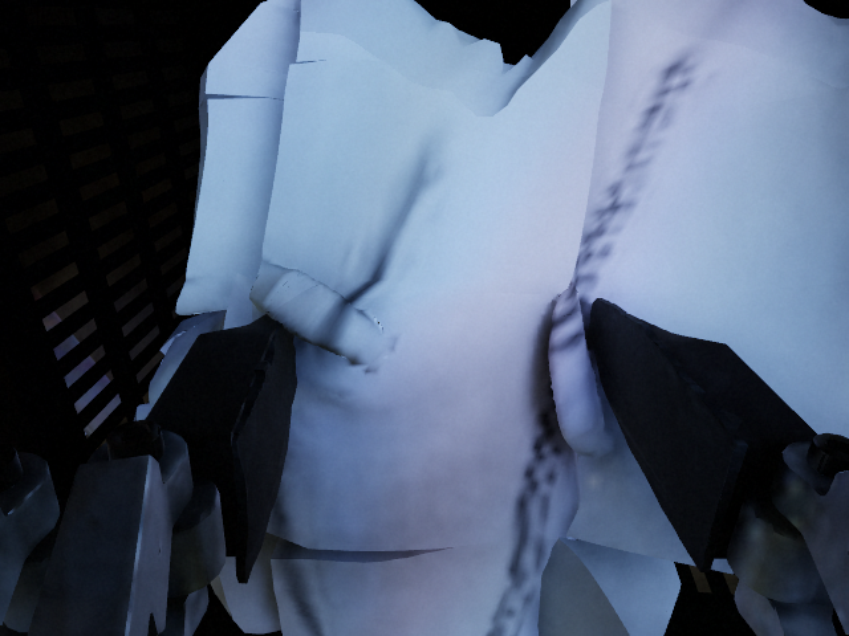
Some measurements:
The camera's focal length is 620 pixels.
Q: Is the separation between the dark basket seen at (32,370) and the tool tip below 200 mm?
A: Yes.
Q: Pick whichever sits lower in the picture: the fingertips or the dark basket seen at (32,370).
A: The dark basket seen at (32,370).
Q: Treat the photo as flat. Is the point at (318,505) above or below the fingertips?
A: Below.
